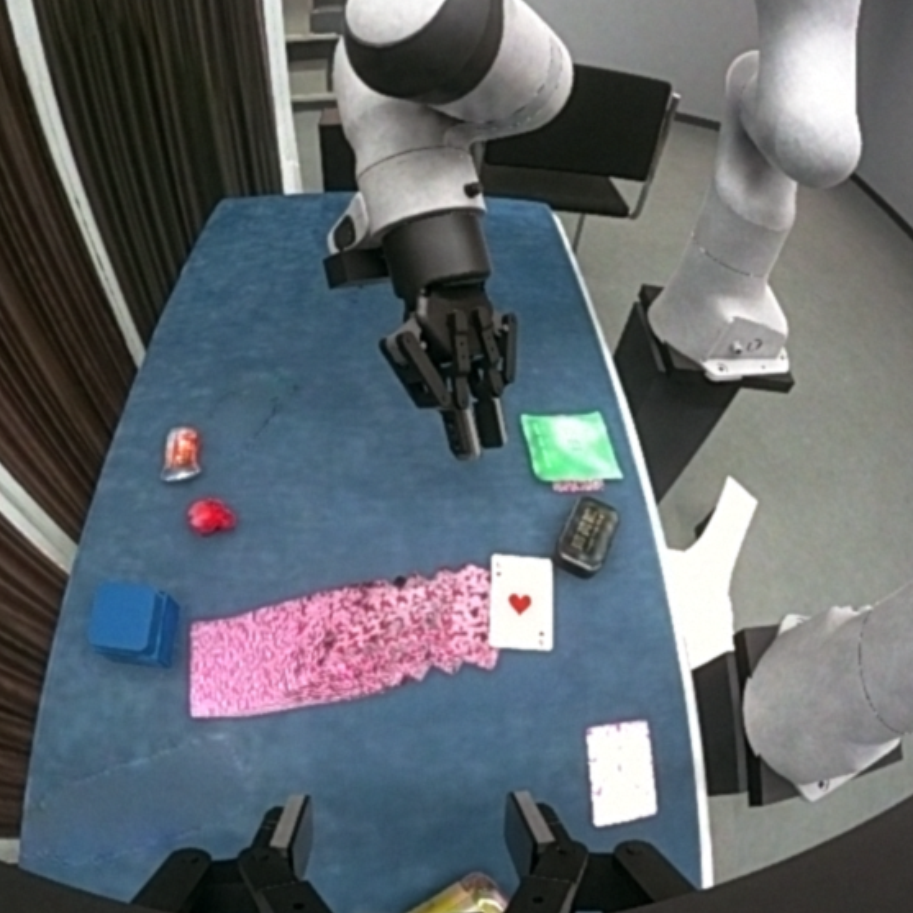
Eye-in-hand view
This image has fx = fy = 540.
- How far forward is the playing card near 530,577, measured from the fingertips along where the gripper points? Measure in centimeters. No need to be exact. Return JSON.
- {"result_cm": 31}
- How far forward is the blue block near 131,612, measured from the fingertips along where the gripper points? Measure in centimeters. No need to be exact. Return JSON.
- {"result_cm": 24}
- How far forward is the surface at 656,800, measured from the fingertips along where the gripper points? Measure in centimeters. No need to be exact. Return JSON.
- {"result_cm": 21}
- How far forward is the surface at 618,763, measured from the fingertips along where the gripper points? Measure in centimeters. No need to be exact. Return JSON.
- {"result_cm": 23}
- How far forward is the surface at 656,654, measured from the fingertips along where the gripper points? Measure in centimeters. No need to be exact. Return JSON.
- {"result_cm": 27}
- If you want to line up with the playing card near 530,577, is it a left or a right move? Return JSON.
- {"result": "right"}
